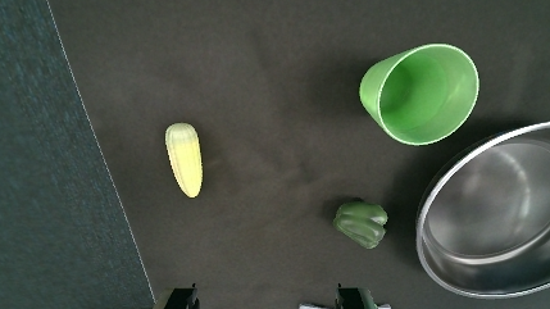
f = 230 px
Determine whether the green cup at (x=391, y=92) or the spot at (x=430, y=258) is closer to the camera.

When the green cup at (x=391, y=92) and the spot at (x=430, y=258) are compared by distance to the camera, the closer is the green cup at (x=391, y=92).

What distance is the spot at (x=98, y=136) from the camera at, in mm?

The spot at (x=98, y=136) has a depth from the camera of 285mm.

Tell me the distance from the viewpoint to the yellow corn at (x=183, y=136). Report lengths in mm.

From where the picture was taken, the yellow corn at (x=183, y=136) is about 248mm away.

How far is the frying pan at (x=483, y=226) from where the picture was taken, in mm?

Seen from the camera, the frying pan at (x=483, y=226) lies at a depth of 304mm.

